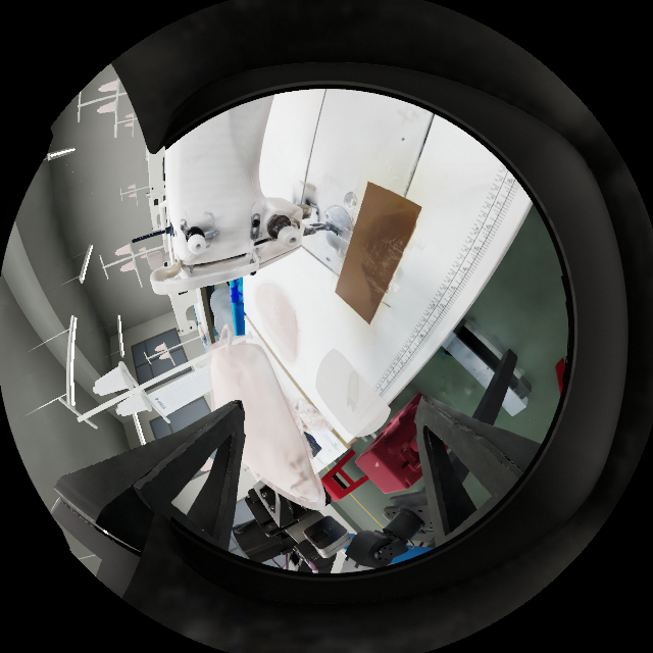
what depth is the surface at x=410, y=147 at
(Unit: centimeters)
It's roughly 18.9 cm from the lens.
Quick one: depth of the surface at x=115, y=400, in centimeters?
Its depth is about 49.0 cm.
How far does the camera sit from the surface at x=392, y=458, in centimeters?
The surface at x=392, y=458 sits about 99.8 cm away.
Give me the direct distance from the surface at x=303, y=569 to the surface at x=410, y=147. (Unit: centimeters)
Straight line: 58.1 cm.
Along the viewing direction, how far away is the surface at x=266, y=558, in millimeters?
225 mm, roughly.
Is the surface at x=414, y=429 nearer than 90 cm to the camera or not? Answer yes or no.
No.
